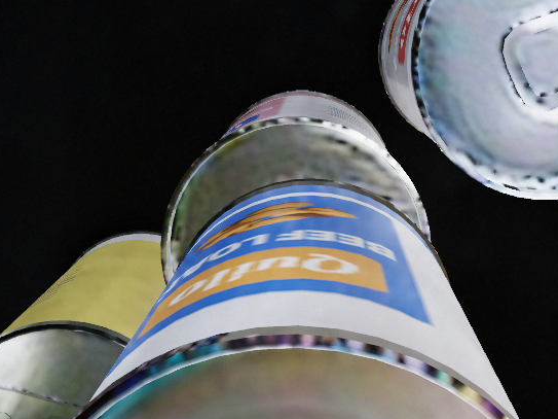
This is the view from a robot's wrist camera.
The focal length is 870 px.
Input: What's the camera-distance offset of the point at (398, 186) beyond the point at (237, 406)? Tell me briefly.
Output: About 9.4cm.
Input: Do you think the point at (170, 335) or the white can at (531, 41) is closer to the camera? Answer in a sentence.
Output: That's the point at (170, 335).
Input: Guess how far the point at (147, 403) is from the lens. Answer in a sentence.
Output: That's 7.8cm.
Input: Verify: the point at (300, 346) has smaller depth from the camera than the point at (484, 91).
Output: yes
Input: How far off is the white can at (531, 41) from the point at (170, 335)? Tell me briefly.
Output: Roughly 10.8cm.
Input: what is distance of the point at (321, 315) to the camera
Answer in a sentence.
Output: That's 8.1cm.
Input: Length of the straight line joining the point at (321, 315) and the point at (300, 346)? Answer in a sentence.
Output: That's roughly 0.8cm.
